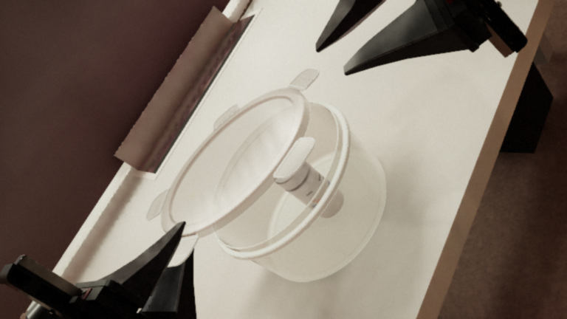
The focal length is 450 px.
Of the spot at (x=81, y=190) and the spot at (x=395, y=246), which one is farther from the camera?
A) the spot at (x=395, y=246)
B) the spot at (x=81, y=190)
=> B)
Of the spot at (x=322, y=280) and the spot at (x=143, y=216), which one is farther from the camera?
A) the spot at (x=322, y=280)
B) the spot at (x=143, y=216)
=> B)
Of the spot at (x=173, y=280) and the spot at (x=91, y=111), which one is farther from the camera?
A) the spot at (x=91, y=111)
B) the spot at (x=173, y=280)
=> A)
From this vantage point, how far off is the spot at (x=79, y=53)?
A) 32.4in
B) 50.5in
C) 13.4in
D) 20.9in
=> A)
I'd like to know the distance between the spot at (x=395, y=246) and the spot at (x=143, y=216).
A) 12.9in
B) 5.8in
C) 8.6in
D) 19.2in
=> D)
